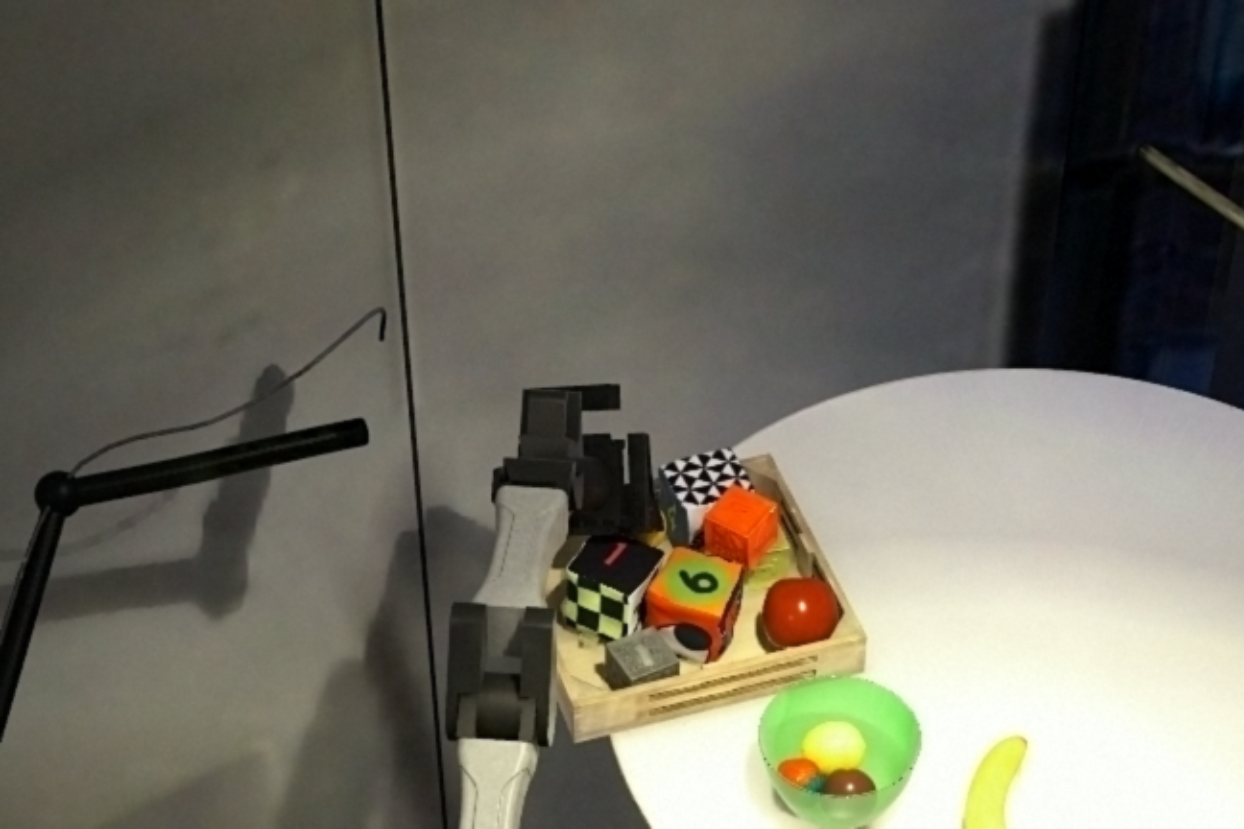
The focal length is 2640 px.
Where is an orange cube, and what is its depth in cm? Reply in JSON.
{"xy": [690, 582], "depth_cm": 260.2}
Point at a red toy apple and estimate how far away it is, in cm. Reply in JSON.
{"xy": [814, 609], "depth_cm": 259.0}
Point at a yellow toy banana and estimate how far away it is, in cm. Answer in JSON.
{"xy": [999, 757], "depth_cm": 250.1}
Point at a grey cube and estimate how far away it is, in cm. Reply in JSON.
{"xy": [642, 655], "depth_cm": 256.3}
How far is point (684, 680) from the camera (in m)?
2.544
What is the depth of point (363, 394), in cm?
288.7
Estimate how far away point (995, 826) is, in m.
2.435
